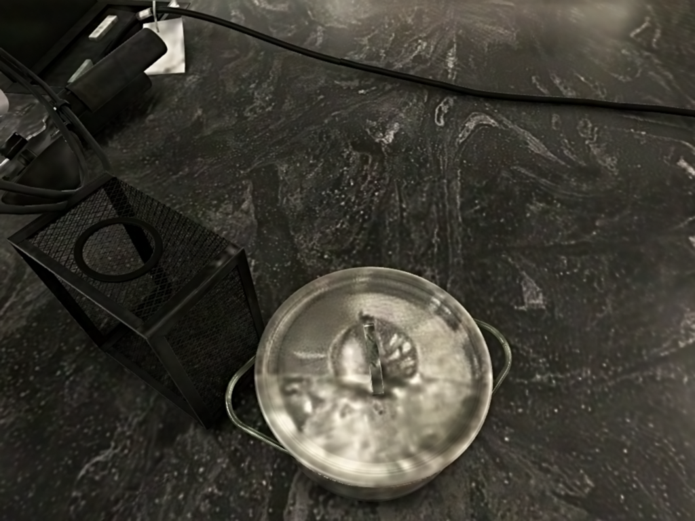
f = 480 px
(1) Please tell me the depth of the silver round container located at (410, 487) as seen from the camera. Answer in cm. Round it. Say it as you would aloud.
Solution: Twenty-five centimetres
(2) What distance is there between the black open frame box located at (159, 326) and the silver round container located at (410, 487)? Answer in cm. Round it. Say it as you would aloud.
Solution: Fifteen centimetres
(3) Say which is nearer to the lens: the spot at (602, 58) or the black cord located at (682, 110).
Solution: The black cord located at (682, 110)
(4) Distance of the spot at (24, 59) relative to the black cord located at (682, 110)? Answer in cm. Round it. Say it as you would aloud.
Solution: Sixty-nine centimetres
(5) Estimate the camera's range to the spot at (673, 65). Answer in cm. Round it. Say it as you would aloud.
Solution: Fifty-three centimetres
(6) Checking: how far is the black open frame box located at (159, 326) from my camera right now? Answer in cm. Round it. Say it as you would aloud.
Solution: Twenty centimetres
